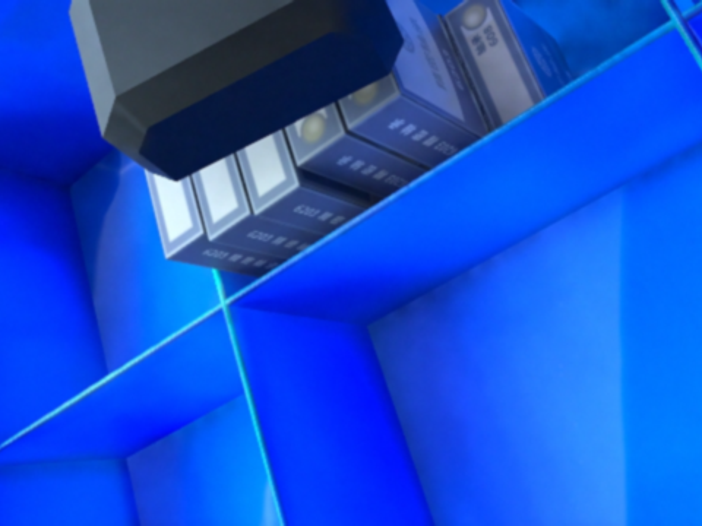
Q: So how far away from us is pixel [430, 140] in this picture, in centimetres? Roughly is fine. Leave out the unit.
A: 21
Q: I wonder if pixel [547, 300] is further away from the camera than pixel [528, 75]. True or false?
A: true
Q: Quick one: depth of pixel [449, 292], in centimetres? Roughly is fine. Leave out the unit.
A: 28
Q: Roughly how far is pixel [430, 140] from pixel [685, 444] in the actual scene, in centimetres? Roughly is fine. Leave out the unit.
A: 11
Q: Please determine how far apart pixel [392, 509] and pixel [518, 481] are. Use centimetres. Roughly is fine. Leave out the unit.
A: 4
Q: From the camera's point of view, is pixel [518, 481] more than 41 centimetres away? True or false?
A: false
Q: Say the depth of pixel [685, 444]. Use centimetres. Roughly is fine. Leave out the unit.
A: 23
